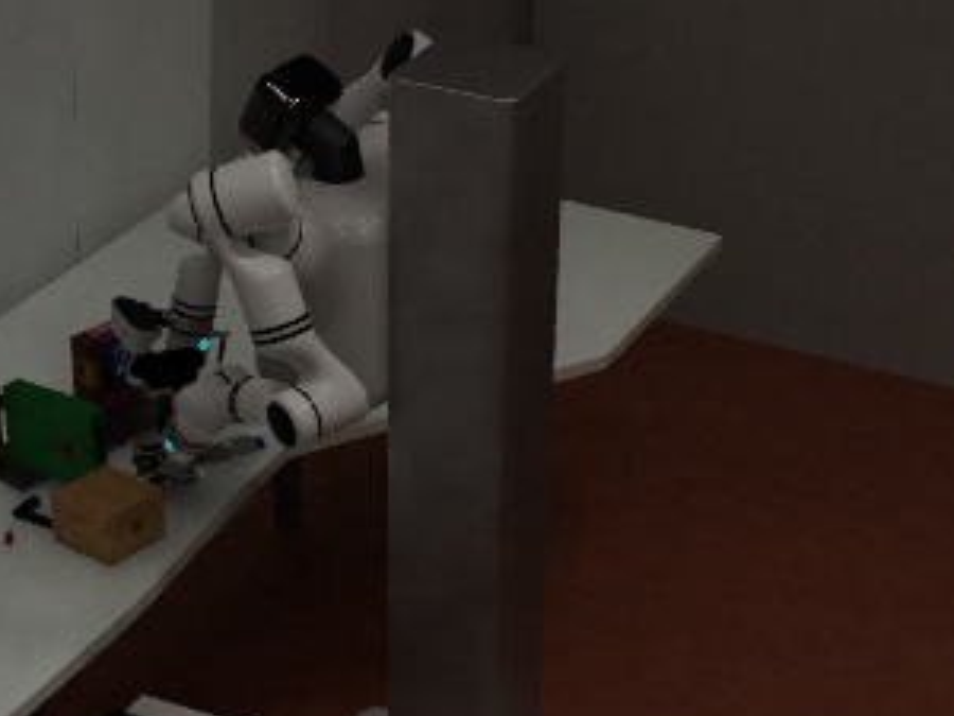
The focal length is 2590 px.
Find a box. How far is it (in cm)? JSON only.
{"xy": [125, 507], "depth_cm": 326.0}
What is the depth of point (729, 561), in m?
4.817
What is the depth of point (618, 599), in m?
4.684
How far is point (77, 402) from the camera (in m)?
3.364
